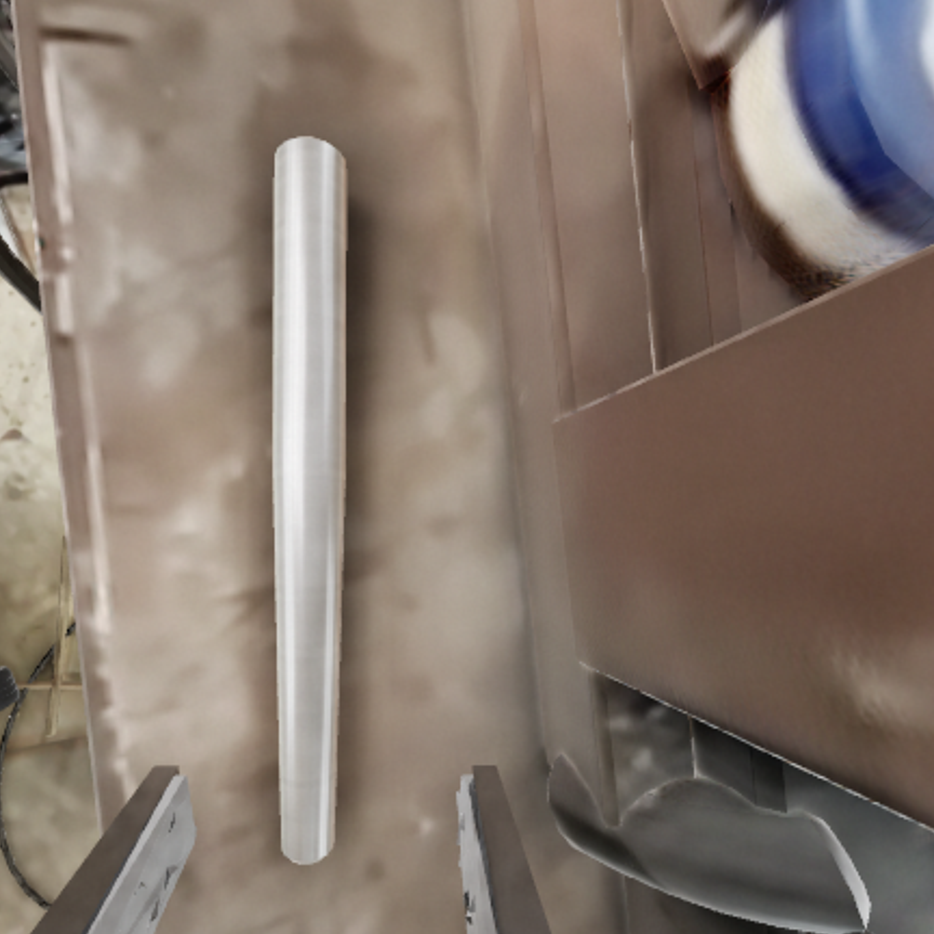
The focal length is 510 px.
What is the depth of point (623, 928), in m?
0.138
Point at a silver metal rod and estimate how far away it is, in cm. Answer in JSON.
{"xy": [312, 837], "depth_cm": 10.4}
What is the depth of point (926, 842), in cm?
9.5
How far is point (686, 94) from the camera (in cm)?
9.0
